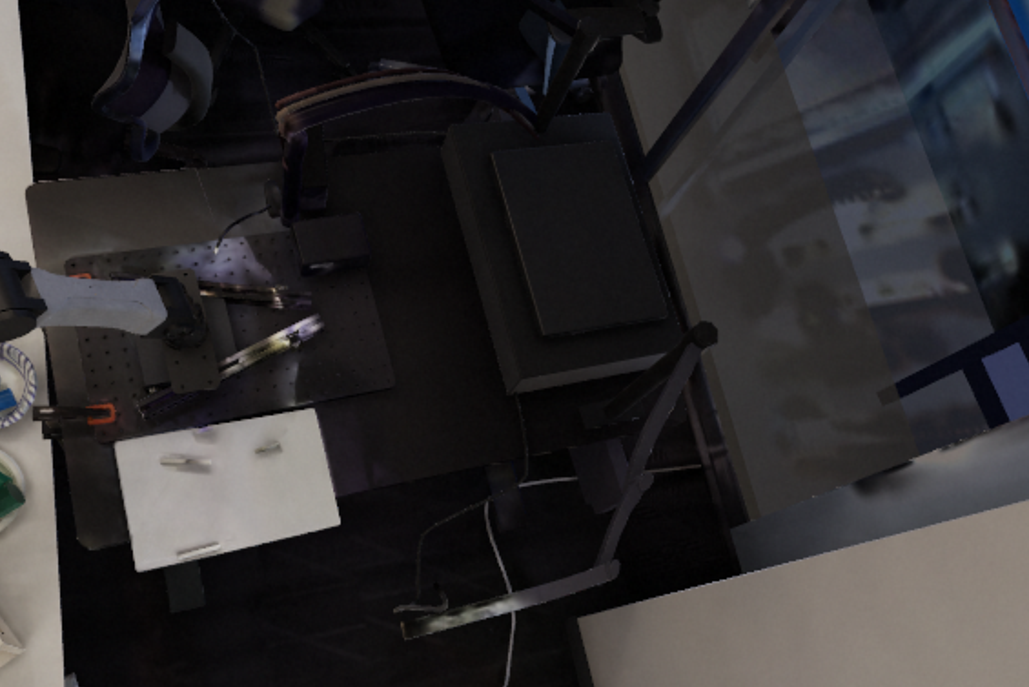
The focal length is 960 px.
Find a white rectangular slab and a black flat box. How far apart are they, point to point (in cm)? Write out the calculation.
White rectangular slab: at (163, 478), depth ≈ 143.4 cm
Black flat box: at (589, 287), depth ≈ 163.5 cm
Offset across the image ≈ 71.8 cm
Depth offset = 163.5 - 143.4 = 20.1 cm
Total distance = √(offset across the image² + depth offset²) = √(71.8² + 20.1²) = 74.6 cm
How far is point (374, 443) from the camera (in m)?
1.552
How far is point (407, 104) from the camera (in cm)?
281.4
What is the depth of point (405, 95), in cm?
140.6
